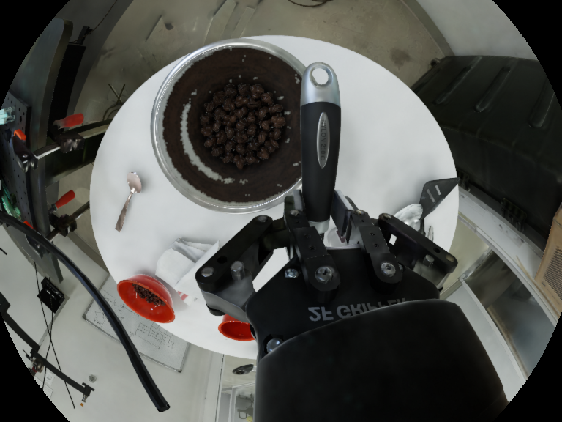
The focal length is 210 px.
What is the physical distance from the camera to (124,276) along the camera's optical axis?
41.1 centimetres

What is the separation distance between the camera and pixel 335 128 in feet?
0.425

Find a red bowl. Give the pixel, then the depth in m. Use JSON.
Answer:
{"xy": [128, 294], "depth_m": 0.397}

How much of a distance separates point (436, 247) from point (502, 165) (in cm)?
57.3

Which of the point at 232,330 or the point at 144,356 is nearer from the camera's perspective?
the point at 232,330

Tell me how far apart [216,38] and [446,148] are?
102.7 centimetres

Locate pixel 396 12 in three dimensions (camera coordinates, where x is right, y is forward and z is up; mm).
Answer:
(619, 602, 1068)

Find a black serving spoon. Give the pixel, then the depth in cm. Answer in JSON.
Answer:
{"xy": [319, 103], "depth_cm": 12.2}

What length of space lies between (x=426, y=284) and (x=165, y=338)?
1.887m

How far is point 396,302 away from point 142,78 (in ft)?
4.183

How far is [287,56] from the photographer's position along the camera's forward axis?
6.37 inches

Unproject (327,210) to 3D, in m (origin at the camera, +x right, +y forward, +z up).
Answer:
(0.035, 0.154, 0.000)

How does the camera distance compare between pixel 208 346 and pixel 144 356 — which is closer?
pixel 208 346

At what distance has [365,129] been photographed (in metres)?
0.270

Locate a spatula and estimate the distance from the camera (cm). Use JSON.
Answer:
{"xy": [446, 186], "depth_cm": 26.9}

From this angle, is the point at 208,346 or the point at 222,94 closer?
the point at 222,94

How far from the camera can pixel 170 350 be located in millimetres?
1244

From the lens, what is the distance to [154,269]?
39.5 cm

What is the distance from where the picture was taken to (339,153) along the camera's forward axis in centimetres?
28.8

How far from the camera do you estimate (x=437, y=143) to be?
0.907ft
